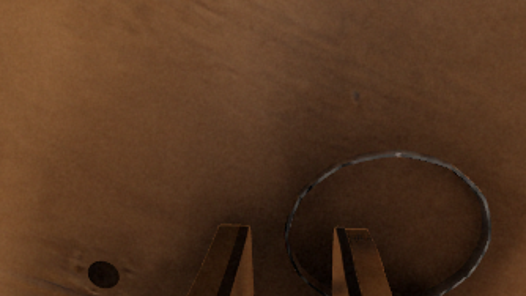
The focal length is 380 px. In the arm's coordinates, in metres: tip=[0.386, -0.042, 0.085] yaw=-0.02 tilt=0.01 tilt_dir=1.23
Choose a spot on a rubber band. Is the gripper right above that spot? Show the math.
Rubber band: pixel (374, 155)
Going straight down, the gripper lands at: (295, 234)
Offset right in the image ≈ 0.019 m
Offset up in the image ≈ 0.023 m
Image right, in the arm's axes = (cos(yaw), sin(yaw)) = (cos(-0.02), sin(-0.02)) = (1.000, -0.020)
Image up, in the arm's axes = (-sin(yaw), cos(yaw)) = (0.020, 1.000)
Move = offset right × image right + offset up × image up = 0.019 × (1.000, -0.020) + 0.023 × (0.020, 1.000) = (0.019, 0.023) m
Goal = tip + move = (0.386, -0.042) + (0.019, 0.023) = (0.405, -0.019) m
Distance to move = √(0.019² + 0.023²) = 0.030 m
Lined up (within 0.02 m)? 0.030 ≥ 0.02, so no
